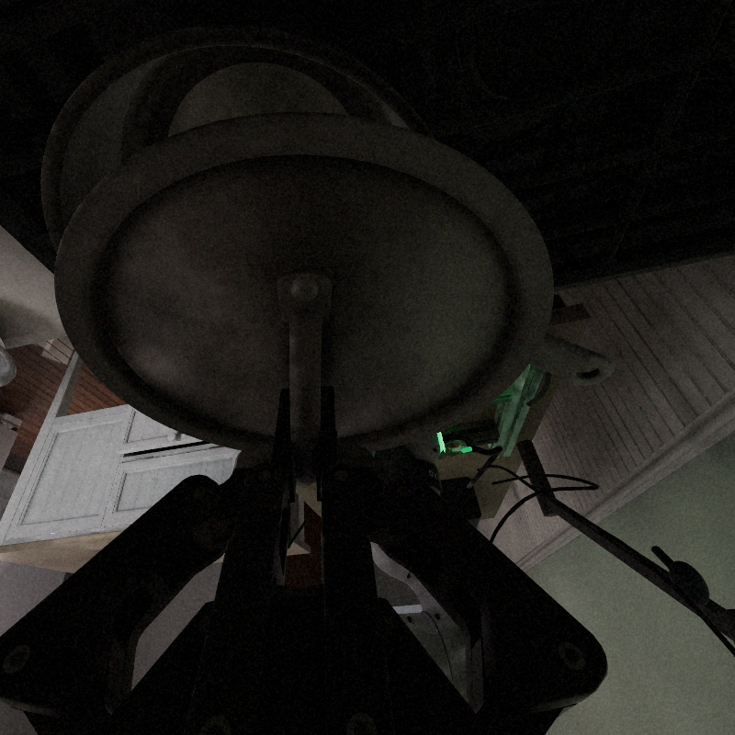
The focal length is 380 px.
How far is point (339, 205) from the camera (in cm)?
11.1
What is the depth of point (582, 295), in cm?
104.0
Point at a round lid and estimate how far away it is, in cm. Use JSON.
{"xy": [175, 252], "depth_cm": 12.2}
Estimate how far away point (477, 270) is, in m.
0.13
